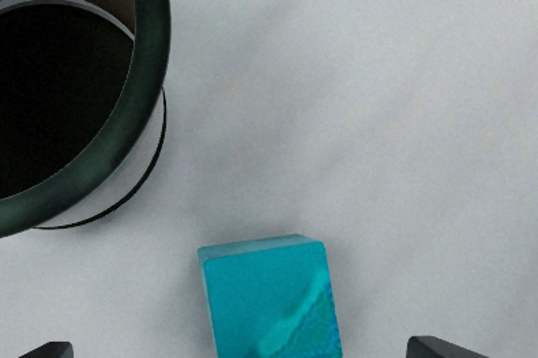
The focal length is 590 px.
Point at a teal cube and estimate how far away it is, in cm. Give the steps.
Pixel: (255, 300)
Endpoints: (208, 314), (333, 293)
Apparent span = sqrt((333 - 208)**2 + (314 - 293)**2) = 127 px
Real span ~ 3.9 cm
Distance = focal length * real span / apparent span = 590 * 3.9 / 127 = 18.1 cm
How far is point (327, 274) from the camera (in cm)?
18.1
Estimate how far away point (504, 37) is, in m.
0.228
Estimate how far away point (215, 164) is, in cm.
22.0
